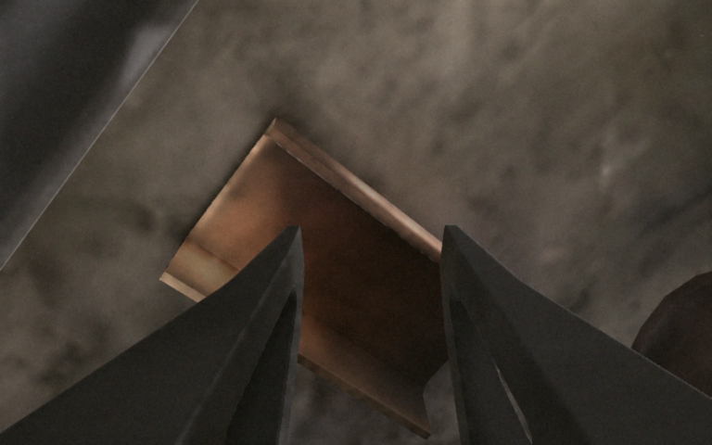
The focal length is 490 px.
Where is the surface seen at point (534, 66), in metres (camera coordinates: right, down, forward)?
(0.070, -0.061, 0.193)

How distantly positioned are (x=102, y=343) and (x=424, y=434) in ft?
0.466

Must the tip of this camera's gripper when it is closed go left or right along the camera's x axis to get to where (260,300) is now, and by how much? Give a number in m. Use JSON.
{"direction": "left", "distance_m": 0.019}

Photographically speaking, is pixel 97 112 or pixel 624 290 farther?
pixel 624 290

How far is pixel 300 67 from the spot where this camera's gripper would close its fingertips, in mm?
93

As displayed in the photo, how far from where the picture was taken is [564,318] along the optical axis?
0.070 meters

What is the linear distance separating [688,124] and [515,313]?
189 millimetres

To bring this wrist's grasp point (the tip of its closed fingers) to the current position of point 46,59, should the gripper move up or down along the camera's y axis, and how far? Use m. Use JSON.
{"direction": "up", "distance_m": 0.031}

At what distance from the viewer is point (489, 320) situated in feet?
0.256

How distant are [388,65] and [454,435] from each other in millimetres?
182

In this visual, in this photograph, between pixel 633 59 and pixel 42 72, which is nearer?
pixel 42 72

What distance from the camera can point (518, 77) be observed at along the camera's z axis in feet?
0.635

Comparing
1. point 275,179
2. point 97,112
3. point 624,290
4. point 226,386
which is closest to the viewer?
point 226,386

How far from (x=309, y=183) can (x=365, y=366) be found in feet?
0.273

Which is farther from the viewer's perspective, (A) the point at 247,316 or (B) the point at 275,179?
(B) the point at 275,179

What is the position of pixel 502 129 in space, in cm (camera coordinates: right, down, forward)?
(5.9, -3.8, 20.0)

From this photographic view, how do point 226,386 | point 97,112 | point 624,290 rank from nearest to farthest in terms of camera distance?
point 226,386, point 97,112, point 624,290

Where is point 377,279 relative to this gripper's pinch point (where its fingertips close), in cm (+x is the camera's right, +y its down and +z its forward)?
(0.5, 1.9, 9.1)

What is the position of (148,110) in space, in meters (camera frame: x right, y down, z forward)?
(-0.077, -0.041, 0.182)

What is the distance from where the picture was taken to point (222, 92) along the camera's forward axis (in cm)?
18.3

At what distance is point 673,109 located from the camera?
205 millimetres

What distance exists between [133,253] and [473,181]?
0.142 m

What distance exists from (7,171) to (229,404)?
0.192 ft

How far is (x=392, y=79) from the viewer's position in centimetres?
18.8

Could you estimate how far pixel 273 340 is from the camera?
4.10 inches

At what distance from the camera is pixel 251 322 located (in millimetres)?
72

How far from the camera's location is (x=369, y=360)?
218 millimetres
